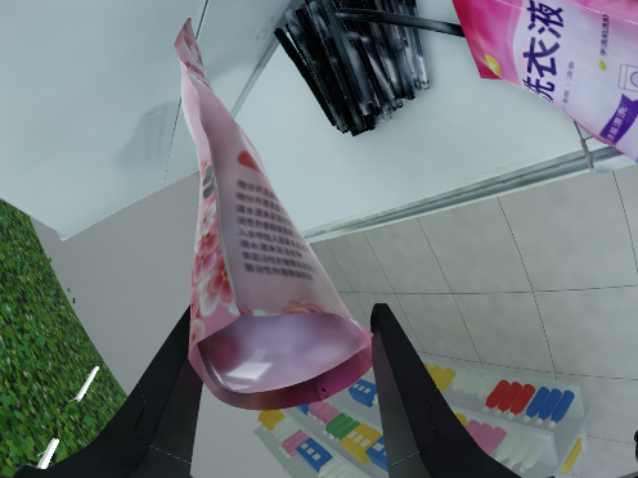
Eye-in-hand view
Lateral offset, tool tip to the black stick at (329,43), in meters? A rough figure will do.
For the black stick at (329,43): 0.03 meters to the right.

Is the black stick at (329,43) still farther away than 0.5 meters along the line the tool tip is pointing?
No.

